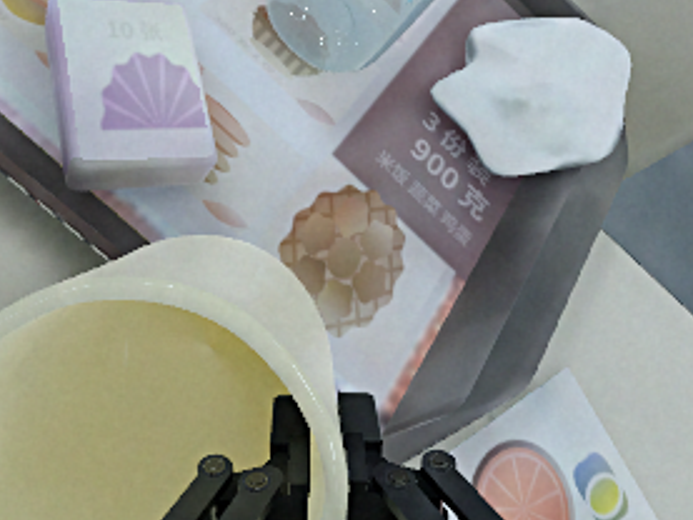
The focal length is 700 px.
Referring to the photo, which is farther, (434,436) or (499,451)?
(499,451)

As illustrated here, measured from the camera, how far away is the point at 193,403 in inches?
9.53

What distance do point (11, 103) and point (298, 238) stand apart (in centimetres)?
12.3

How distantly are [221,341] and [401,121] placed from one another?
0.157 m

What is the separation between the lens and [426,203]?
1.095 ft

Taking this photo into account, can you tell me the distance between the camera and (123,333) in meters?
0.236

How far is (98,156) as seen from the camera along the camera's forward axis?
0.239 metres

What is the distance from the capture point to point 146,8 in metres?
0.267

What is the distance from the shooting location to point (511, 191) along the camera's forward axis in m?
0.364

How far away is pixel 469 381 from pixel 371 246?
0.232 feet

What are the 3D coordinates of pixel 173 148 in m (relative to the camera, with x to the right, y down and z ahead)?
(-0.064, -0.041, 0.254)

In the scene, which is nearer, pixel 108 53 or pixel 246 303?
pixel 246 303

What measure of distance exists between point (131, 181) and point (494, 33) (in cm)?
20.8

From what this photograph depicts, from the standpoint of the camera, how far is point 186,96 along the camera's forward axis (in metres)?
0.263

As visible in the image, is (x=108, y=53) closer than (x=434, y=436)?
Yes

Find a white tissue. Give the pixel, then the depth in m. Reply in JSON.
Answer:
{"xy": [529, 78], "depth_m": 0.350}

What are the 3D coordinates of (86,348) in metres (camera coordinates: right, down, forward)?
(-0.084, 0.028, 0.219)

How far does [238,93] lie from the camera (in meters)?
0.302
